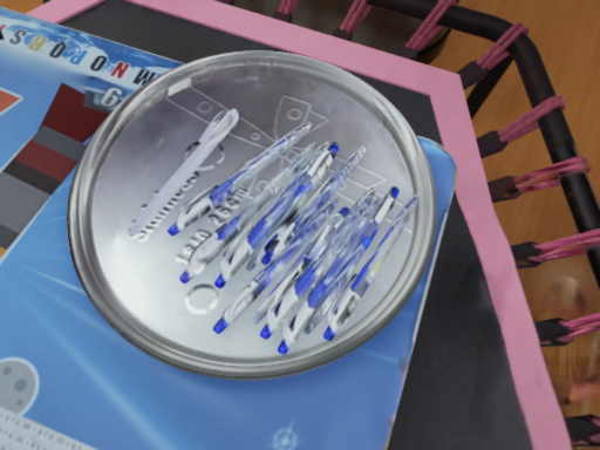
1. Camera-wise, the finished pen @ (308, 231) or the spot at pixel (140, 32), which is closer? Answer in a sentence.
That's the finished pen @ (308, 231).
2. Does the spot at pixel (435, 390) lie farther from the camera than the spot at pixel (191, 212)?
yep
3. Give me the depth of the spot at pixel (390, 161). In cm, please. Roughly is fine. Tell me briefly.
40 cm from the camera.
